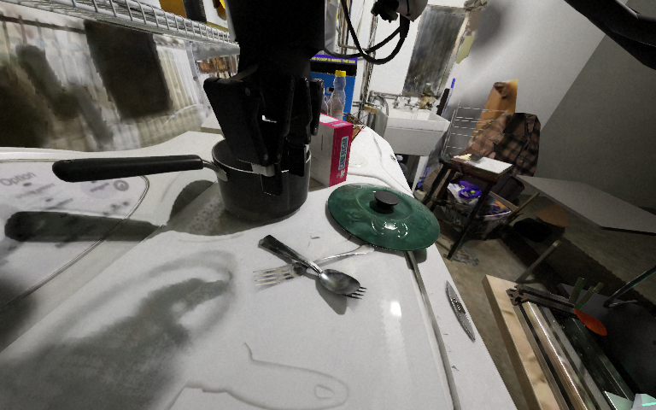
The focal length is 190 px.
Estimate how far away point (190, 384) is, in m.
0.176
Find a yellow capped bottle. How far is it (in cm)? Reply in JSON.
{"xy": [338, 93], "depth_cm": 68.3}
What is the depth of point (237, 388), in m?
0.177
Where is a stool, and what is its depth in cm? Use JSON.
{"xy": [496, 169], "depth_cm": 122.3}
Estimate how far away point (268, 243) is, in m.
0.318
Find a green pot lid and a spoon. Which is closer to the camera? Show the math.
Green pot lid: pixel (371, 215), depth ≈ 37.3 cm
Spoon: pixel (342, 282), depth ≈ 26.7 cm
Depths: 26.7 < 37.3
Closer: spoon
